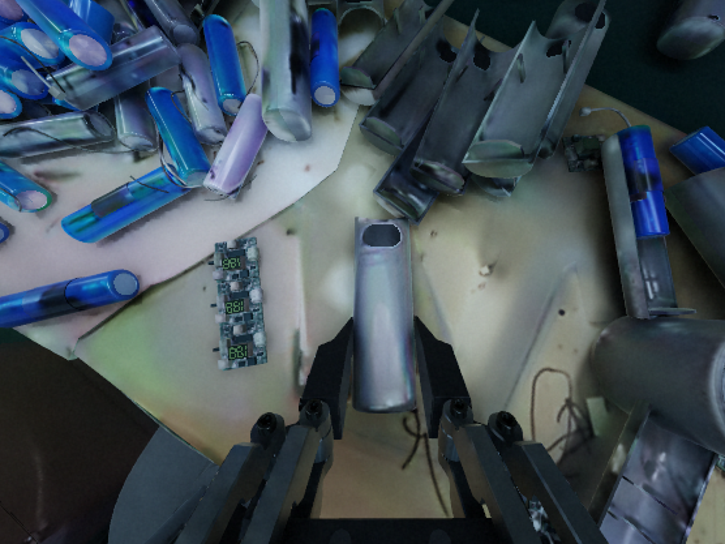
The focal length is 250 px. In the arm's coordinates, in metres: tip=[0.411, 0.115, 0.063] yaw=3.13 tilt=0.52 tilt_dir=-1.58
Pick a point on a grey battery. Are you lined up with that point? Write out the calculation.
Grey battery: at (127, 72)
Spot straight below the gripper: (383, 318)
Gap right in the picture ~ -0.145 m
Gap up in the picture ~ 0.137 m
Picture right, in the arm's axes = (cos(yaw), sin(yaw)) = (cos(3.13), sin(3.13)) = (-1.000, 0.012)
Picture up, in the arm's axes = (-sin(yaw), cos(yaw)) = (-0.012, -1.000)
Move = gap right * picture right + gap up * picture up = -0.145 * (-1.000, 0.012) + 0.137 * (-0.012, -1.000) = (0.143, -0.139) m
New position = tip + move = (0.411, 0.115) + (0.143, -0.139) = (0.554, -0.024) m
Distance to move = sqrt(0.143**2 + (-0.139)**2) = 0.199 m
Lined up (within 0.02 m)? 0.199 >= 0.02, so no
